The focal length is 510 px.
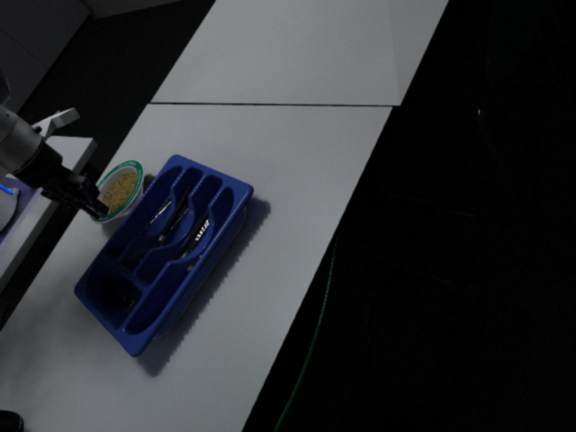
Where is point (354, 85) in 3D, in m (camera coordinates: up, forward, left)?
(0.246, 0.955, -0.124)

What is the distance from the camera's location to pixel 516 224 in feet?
4.69

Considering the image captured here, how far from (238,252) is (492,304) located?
2.631 ft

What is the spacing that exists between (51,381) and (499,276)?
1116 mm

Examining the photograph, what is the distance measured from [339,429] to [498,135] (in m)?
1.01

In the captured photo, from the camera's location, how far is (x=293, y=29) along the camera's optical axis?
116.3 cm

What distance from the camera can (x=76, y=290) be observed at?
3.289 ft

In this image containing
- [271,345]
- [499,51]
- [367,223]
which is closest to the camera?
[271,345]

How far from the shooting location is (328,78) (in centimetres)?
100.5

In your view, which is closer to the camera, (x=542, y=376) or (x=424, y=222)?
(x=542, y=376)

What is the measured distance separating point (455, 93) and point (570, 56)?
1.904 feet

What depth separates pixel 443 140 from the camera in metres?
1.71

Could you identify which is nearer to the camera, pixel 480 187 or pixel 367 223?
pixel 480 187

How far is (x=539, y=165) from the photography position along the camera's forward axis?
1484 millimetres

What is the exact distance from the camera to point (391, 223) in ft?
5.43

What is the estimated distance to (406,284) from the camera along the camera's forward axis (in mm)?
1514

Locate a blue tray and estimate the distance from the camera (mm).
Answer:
(165, 276), 893 mm

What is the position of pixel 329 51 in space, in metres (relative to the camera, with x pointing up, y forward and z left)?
(0.339, 1.048, -0.086)
